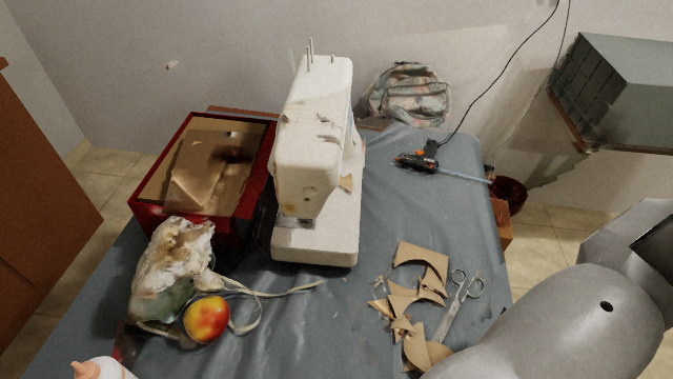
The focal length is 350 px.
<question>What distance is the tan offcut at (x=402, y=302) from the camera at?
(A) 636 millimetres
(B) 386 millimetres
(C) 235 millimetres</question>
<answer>(A) 636 millimetres</answer>
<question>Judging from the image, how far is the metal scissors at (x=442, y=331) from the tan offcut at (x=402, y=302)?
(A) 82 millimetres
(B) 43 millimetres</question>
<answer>(A) 82 millimetres</answer>
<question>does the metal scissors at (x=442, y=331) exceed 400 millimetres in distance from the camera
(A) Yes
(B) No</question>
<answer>(A) Yes</answer>
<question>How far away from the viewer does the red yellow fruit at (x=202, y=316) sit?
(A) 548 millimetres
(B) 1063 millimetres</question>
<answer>(A) 548 millimetres</answer>
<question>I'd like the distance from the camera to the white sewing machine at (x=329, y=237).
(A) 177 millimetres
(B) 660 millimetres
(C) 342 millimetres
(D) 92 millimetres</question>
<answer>(B) 660 millimetres</answer>
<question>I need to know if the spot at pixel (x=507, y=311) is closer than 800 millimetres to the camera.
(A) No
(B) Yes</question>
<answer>(B) Yes</answer>
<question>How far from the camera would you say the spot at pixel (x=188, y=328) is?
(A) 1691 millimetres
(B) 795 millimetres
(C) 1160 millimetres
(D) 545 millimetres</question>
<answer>(D) 545 millimetres</answer>
